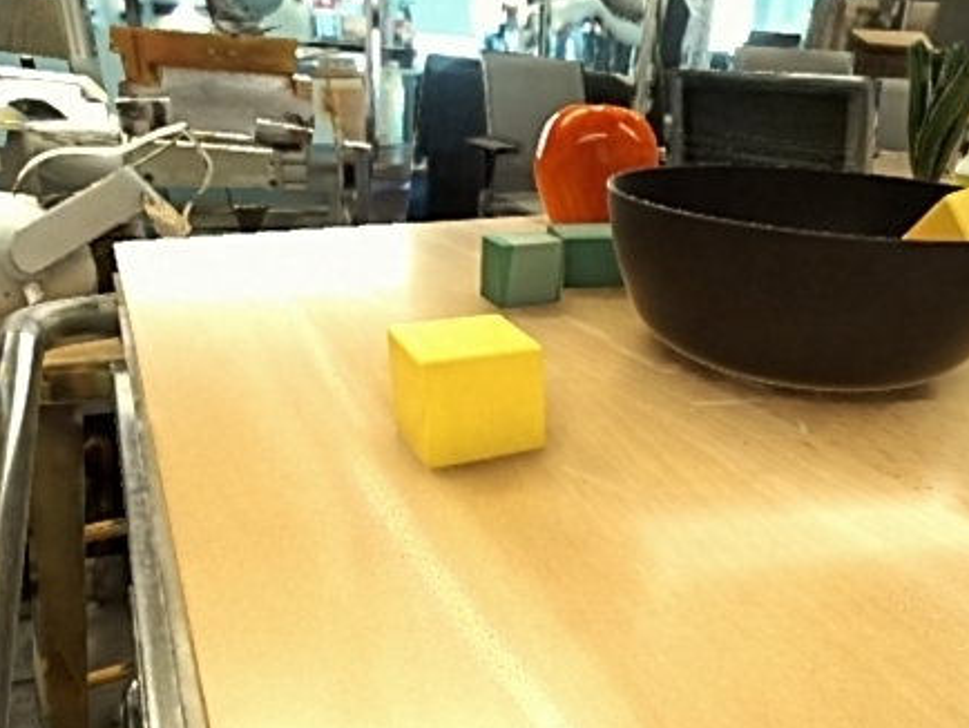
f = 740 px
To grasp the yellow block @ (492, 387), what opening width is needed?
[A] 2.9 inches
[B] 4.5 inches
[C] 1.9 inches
C
